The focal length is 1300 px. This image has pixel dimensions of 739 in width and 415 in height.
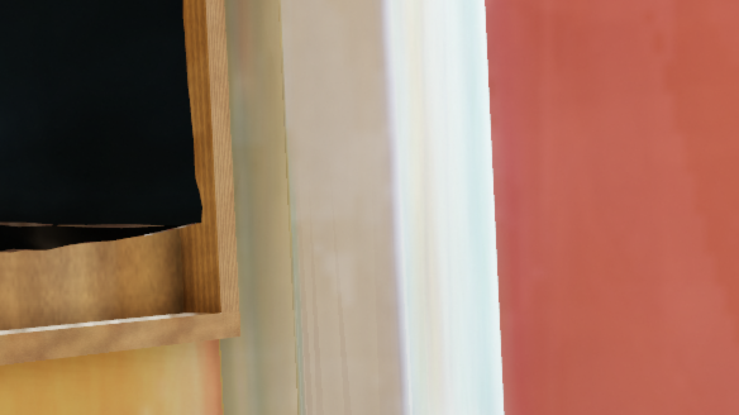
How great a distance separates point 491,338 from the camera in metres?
0.469

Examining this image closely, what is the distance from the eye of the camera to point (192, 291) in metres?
0.411

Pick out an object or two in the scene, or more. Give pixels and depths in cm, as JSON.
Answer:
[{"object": "wooden tray wall", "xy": [98, 338], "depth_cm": 36.6}]

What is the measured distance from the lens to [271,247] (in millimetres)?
447

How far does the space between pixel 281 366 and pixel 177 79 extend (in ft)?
0.748

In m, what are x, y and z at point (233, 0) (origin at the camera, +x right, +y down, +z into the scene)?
(-0.048, -0.072, 0.457)

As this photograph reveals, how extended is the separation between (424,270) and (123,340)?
0.372 feet

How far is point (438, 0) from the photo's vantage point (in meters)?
0.454

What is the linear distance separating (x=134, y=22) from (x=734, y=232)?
21.3 centimetres

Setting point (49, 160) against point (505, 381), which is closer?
point (49, 160)

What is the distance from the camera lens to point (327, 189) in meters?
0.431

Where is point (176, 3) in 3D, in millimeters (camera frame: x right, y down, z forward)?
(-34, -36, 231)

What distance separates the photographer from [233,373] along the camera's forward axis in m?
0.460

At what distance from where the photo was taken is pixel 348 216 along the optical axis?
43.1 cm

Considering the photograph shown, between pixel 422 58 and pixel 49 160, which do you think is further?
pixel 422 58

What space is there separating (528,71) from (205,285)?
12.4 cm

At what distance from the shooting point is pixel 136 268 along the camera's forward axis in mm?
400
